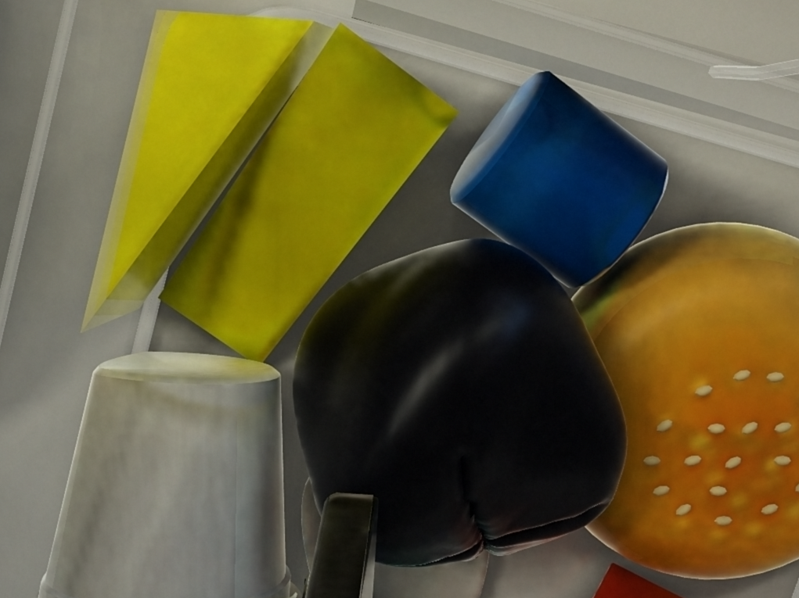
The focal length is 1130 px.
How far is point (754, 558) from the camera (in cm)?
22.0
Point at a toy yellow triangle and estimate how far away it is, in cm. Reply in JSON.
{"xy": [212, 129], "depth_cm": 19.0}
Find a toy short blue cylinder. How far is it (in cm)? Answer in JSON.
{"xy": [551, 193], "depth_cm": 19.5}
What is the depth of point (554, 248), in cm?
20.1
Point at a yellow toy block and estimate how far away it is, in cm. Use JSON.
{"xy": [251, 298], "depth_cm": 21.6}
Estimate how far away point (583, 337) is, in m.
0.188
